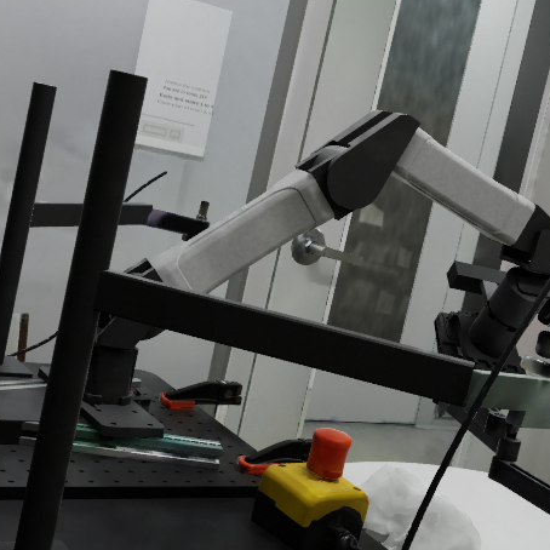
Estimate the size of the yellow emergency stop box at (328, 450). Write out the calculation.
Physical size: about 4.6 cm
Endpoints: (321, 476), (335, 429)
Size in pixels = sqrt((335 - 321)^2 + (476 - 429)^2) = 49 px
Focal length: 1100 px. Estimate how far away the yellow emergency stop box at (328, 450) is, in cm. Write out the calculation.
Depth = focal length * physical size / size in pixels = 1100 * 4.6 / 49 = 103.3 cm
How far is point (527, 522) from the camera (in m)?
1.71
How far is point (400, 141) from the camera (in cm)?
118.2
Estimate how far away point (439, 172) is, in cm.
122.4
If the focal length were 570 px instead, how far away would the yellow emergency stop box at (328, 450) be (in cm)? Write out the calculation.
Depth = focal length * physical size / size in pixels = 570 * 4.6 / 49 = 53.5 cm
